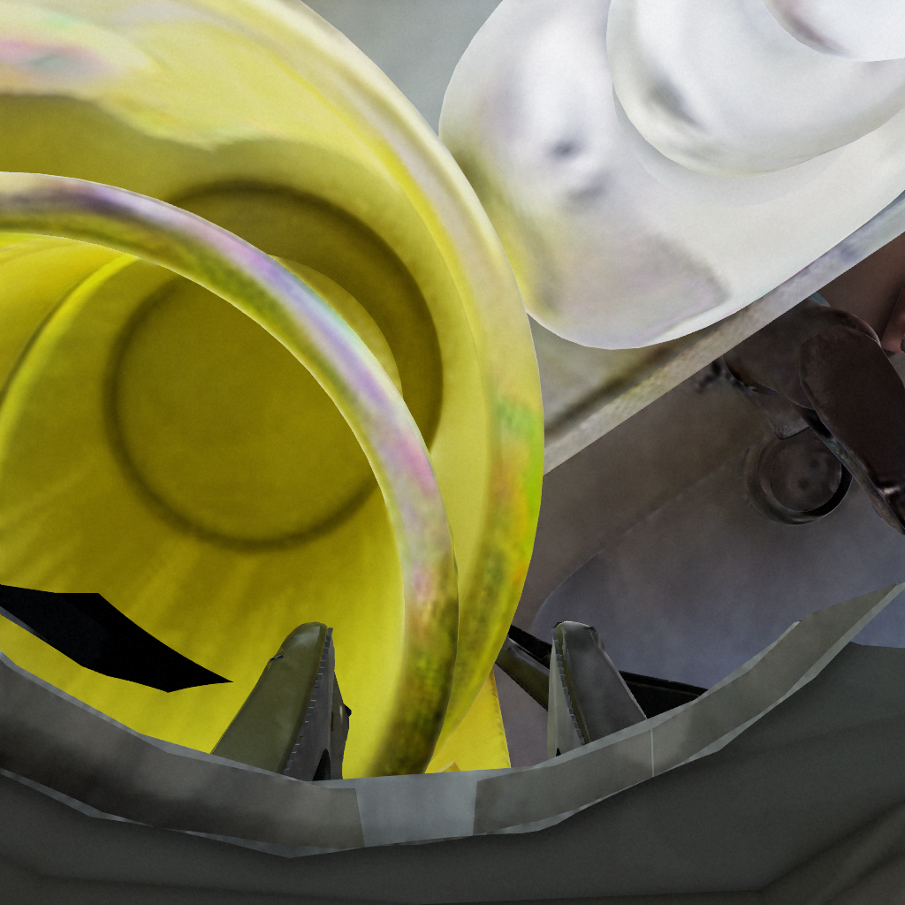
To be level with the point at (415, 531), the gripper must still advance 1.1 centimeters.
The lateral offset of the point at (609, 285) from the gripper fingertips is 2.2 centimeters to the right.
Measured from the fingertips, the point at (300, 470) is 14.6 centimeters away.
